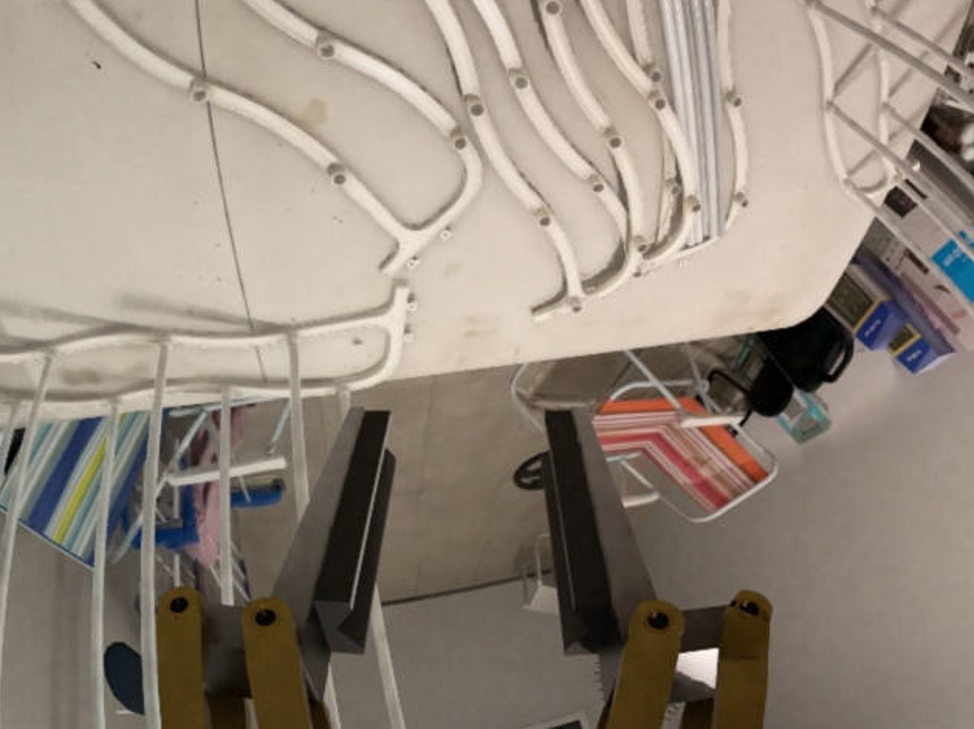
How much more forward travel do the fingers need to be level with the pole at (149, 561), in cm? Approximately 14.1 cm.
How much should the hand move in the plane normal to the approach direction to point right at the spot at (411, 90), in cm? It's 5.6 cm left and 7.7 cm up.
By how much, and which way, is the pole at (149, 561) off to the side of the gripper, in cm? 27.6 cm left, roughly.
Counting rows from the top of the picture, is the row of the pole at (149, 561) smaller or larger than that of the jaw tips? The row number is larger for the pole at (149, 561).
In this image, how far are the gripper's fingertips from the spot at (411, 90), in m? 0.391 m from the fingertips.
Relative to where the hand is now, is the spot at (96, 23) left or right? The answer is left.
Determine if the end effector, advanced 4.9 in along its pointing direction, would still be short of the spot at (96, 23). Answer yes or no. yes
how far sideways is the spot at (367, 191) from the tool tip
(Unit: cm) 10.3 cm left.
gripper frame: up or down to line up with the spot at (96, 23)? It's up in the gripper's frame.
